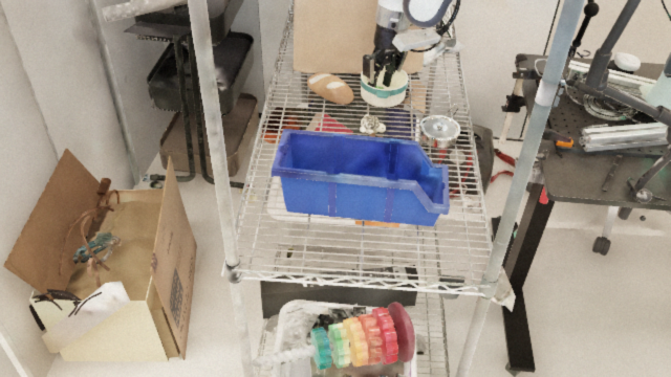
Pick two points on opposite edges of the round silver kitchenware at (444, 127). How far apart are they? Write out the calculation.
Real size: about 9.8 cm
Edges: (420, 127), (460, 127)
Size in the image = 460 - 420 = 40 px
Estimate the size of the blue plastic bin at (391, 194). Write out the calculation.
Real size: about 37.3 cm
Edges: (271, 168), (448, 186)
Size in the image = sqrt((448 - 271)^2 + (186 - 168)^2) = 178 px
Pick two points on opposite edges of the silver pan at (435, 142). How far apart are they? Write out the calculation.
Real size: about 8.1 cm
Edges: (421, 138), (454, 143)
Size in the image = sqrt((454 - 421)^2 + (143 - 138)^2) = 33 px
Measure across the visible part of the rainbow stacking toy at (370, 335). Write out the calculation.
Real size: about 12.4 cm
Edges: (367, 314), (376, 364)
Size in the image = sqrt((376 - 367)^2 + (364 - 314)^2) = 51 px
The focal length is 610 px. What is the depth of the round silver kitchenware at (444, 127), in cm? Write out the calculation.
Depth = focal length * real size / size in the image = 610 * 9.8 / 40 = 149.4 cm
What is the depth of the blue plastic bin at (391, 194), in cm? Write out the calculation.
Depth = focal length * real size / size in the image = 610 * 37.3 / 178 = 127.8 cm
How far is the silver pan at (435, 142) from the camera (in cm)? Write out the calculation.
Depth = focal length * real size / size in the image = 610 * 8.1 / 33 = 149.7 cm
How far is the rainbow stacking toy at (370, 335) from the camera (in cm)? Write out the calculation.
Depth = focal length * real size / size in the image = 610 * 12.4 / 51 = 148.3 cm
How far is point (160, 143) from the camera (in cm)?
231.6
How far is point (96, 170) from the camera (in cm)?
205.5
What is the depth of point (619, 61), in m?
1.62
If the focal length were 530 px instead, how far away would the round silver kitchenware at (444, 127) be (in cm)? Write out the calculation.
Depth = focal length * real size / size in the image = 530 * 9.8 / 40 = 129.8 cm
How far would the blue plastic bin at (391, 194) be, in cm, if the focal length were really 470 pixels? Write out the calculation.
Depth = focal length * real size / size in the image = 470 * 37.3 / 178 = 98.5 cm
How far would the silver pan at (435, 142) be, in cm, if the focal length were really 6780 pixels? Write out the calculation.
Depth = focal length * real size / size in the image = 6780 * 8.1 / 33 = 1664.2 cm
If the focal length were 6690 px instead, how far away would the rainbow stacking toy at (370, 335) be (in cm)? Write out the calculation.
Depth = focal length * real size / size in the image = 6690 * 12.4 / 51 = 1626.6 cm
